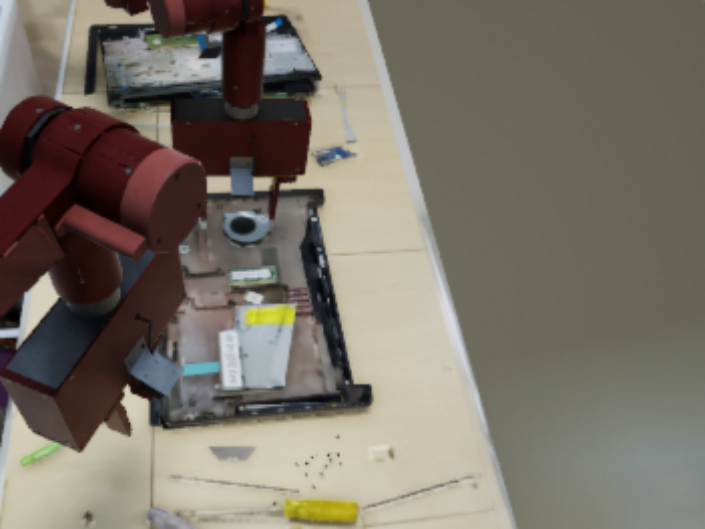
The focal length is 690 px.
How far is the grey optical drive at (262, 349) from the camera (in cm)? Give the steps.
Actual span ≈ 8.7 cm
Edges: (219, 349), (288, 349)
Span in pixels = 288 − 219 = 69 px
Distance from the camera = focal length × actual span / span in pixels = 690 × 8.7 / 69 = 87.0 cm
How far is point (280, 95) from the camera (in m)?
1.22
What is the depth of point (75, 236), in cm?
37.2
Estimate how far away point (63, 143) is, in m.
0.35
